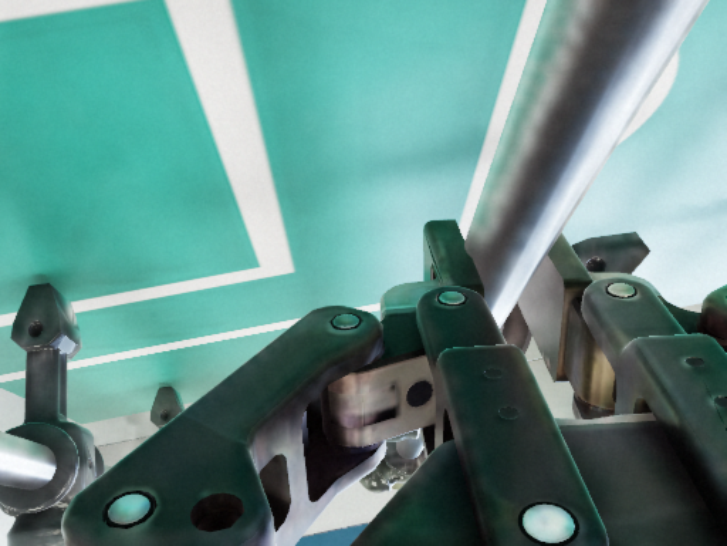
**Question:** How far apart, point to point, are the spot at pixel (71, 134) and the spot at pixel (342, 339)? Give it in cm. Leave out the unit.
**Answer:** 13.6

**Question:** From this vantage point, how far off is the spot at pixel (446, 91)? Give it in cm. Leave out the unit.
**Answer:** 23.4

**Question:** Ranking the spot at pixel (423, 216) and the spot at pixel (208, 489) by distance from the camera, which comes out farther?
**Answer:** spot at pixel (423, 216)

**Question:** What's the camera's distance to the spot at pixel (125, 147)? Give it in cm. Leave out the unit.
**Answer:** 22.7

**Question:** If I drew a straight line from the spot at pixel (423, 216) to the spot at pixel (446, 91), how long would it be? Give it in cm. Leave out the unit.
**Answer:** 9.4

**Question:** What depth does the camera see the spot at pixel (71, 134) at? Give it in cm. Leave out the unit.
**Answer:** 21.6

